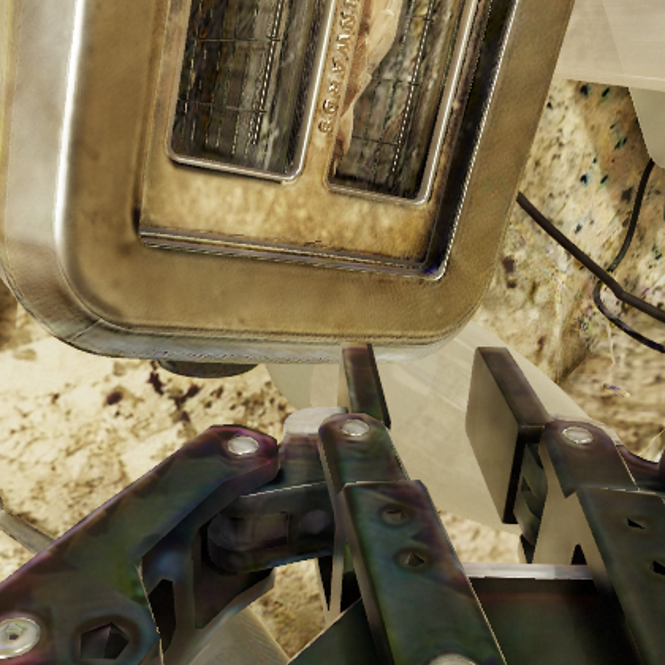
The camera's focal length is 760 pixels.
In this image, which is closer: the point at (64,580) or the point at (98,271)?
the point at (64,580)

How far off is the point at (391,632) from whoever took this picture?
roughly 77 millimetres

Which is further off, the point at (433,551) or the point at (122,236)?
the point at (122,236)

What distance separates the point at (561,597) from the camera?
roughly 93 millimetres

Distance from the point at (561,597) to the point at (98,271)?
roughly 150 millimetres

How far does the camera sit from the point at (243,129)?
roughly 276 millimetres

